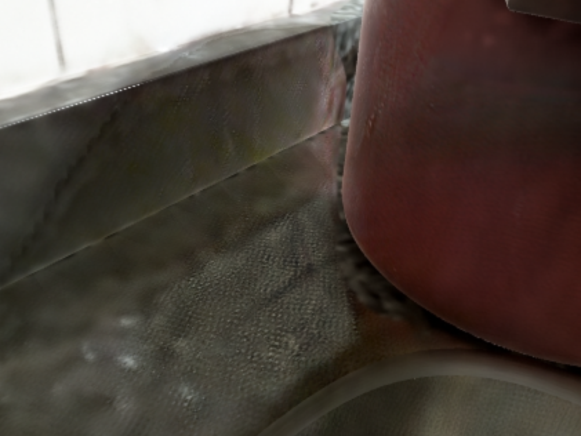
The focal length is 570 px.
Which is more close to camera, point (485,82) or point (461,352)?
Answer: point (485,82)
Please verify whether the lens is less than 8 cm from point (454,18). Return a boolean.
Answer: false
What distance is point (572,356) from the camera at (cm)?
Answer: 22.4
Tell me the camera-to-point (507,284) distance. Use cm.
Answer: 21.7
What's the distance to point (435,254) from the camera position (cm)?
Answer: 23.1
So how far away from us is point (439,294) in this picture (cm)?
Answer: 23.8
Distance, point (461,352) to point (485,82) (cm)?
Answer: 11.6
